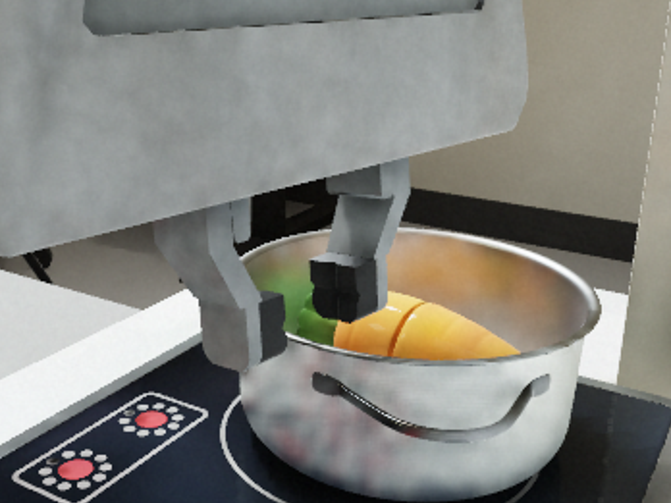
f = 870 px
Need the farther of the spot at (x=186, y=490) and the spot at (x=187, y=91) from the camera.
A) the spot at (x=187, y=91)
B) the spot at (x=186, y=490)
B)
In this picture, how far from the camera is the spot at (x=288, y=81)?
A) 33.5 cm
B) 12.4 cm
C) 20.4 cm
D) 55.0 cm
C)
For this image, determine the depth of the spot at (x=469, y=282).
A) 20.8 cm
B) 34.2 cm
B)
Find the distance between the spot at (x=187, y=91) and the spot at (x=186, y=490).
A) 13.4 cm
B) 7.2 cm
A)
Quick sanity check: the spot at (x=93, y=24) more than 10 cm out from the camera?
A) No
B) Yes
B)
